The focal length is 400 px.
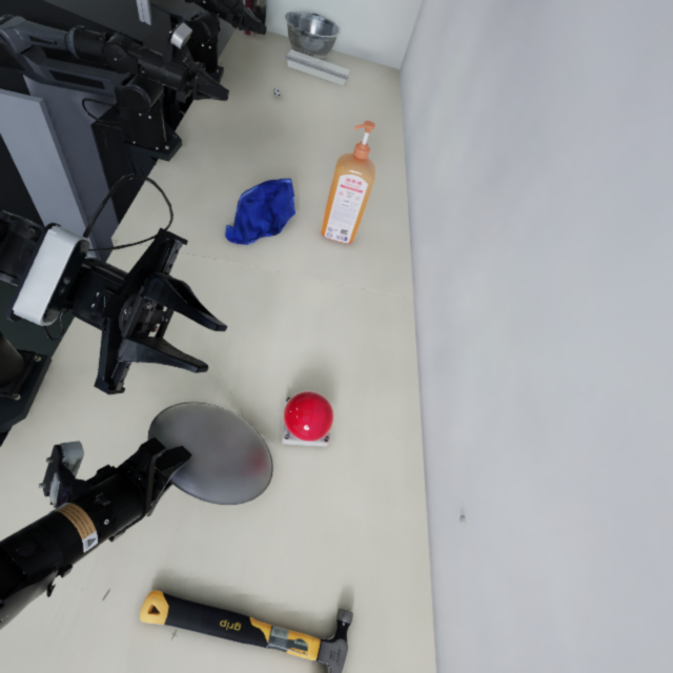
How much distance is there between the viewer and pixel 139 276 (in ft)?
1.187

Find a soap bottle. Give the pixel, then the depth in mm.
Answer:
(347, 220), 964 mm

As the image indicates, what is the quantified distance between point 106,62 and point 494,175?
854 millimetres

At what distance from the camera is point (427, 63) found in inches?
50.12

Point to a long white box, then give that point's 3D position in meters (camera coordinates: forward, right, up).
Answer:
(294, 57), at (1.532, -0.161, 1.079)

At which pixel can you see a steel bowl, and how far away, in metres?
(317,41), 1.496 metres

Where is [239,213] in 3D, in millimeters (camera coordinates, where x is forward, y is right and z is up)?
(958, -235, 296)

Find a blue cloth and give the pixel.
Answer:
(266,203)

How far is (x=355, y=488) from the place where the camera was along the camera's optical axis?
68.8 cm

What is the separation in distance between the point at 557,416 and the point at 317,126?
4.035ft

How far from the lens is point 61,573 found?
1.229 feet

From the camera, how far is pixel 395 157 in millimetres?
1325

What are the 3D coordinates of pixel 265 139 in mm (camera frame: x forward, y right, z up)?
(1215, -218, 604)

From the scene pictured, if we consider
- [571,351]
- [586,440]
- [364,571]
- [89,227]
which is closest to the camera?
[89,227]

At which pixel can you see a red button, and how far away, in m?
[306,412], 0.665 m

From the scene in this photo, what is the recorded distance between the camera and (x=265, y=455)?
0.642 metres

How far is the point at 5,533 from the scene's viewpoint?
21.53 inches

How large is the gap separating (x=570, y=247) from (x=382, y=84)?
1.486m

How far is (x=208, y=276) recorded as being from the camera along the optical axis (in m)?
0.874

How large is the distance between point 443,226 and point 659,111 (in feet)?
1.655

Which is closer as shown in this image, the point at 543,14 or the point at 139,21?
the point at 543,14

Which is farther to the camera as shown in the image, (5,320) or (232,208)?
(5,320)
